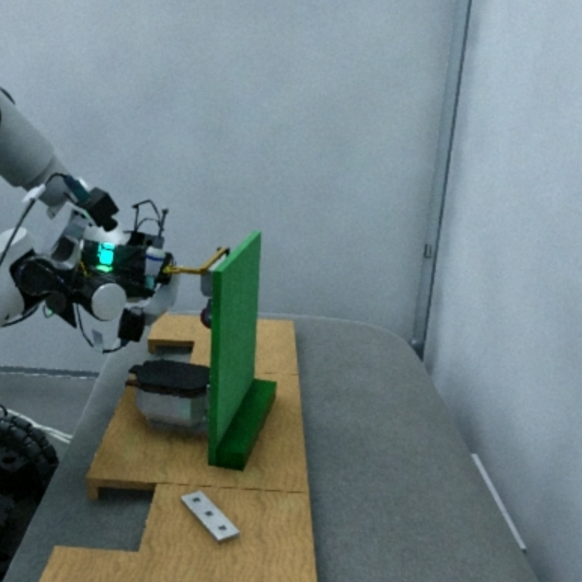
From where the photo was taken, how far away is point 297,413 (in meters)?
0.916

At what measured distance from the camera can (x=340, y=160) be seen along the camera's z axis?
1502mm

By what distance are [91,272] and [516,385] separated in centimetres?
71.4

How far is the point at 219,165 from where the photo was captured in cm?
149.8

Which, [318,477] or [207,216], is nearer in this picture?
[318,477]

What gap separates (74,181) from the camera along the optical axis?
2.223 feet

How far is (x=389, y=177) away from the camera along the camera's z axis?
1.514 m

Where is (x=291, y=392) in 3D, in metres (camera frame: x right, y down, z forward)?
(-0.001, 0.144, 0.974)

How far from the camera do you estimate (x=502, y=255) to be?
120.9cm

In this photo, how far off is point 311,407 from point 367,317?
657 millimetres

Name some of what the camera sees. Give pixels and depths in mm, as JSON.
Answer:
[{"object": "light grey rectangular block", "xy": [201, 510], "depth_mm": 688}, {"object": "green upright panel", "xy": [232, 395], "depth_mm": 829}]

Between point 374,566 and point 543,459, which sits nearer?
point 374,566

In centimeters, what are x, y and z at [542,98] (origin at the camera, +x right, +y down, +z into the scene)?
(36.5, -28.2, 108.5)

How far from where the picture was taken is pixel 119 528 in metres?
0.700

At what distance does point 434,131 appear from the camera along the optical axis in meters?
1.491

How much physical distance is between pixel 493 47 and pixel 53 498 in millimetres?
1083

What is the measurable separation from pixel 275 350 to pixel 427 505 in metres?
0.394
